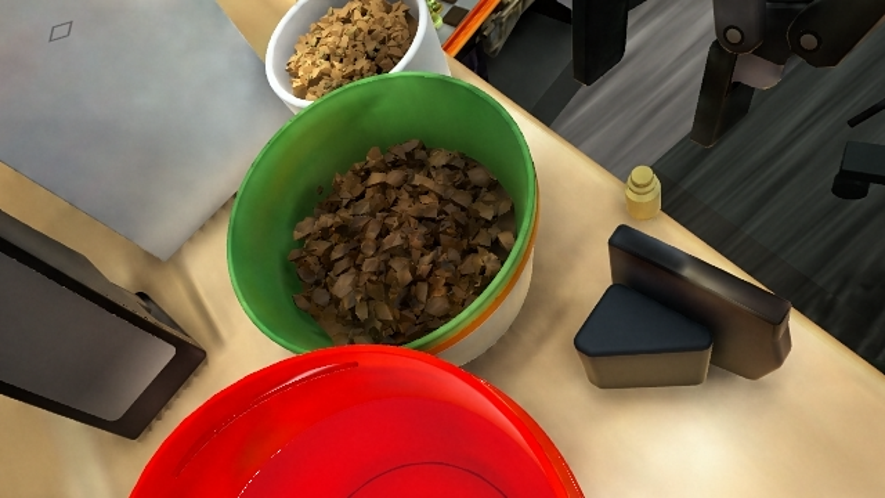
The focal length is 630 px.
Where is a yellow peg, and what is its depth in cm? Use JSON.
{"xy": [638, 183], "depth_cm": 24.3}
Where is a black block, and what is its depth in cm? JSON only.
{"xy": [656, 321], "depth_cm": 19.8}
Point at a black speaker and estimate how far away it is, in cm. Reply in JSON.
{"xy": [60, 327], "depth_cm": 24.0}
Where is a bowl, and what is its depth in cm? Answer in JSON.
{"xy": [469, 328], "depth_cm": 20.5}
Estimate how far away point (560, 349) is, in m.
0.249
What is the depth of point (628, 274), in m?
0.202
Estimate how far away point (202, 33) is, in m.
0.282
